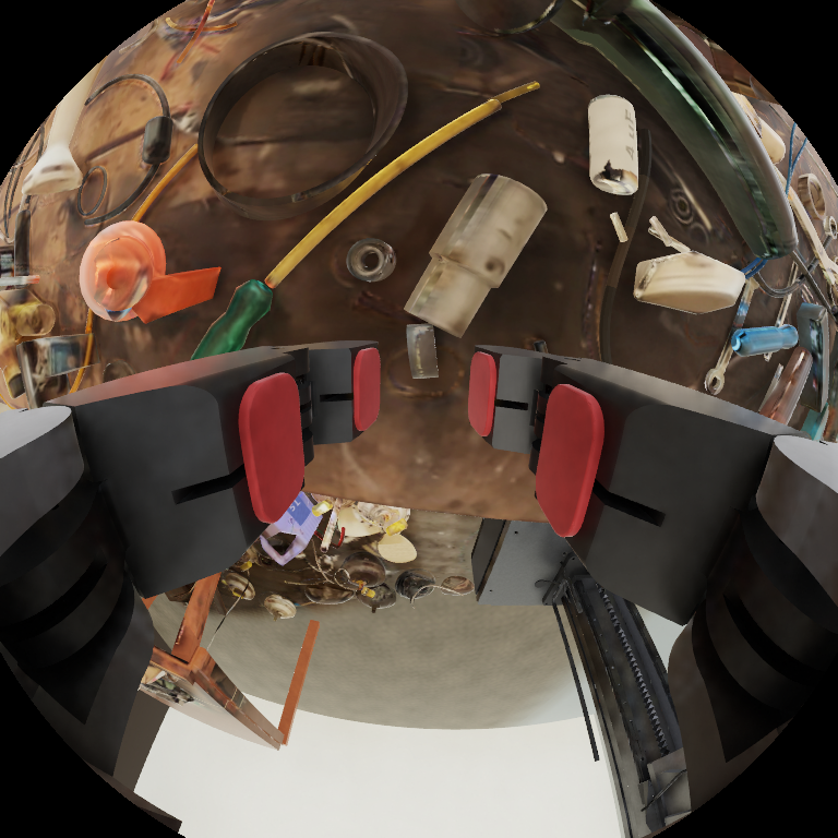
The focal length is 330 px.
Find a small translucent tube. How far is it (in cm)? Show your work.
Location: (426, 356)
Edge pixels: (419, 324), (424, 377)
Size in the image = sqrt((424 - 419)^2 + (377 - 324)^2) = 53 px
Physical size ≈ 2.7 cm
Depth = focal length * physical size / size in the image = 330 * 2.7 / 53 = 16.8 cm
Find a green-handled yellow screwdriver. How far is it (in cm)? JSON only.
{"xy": [259, 295], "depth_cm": 15.5}
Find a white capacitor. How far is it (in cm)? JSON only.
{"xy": [610, 144], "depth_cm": 11.0}
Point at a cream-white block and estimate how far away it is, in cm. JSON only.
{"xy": [670, 278], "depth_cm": 13.0}
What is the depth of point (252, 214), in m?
0.14
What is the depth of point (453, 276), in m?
0.14
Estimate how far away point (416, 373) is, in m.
0.17
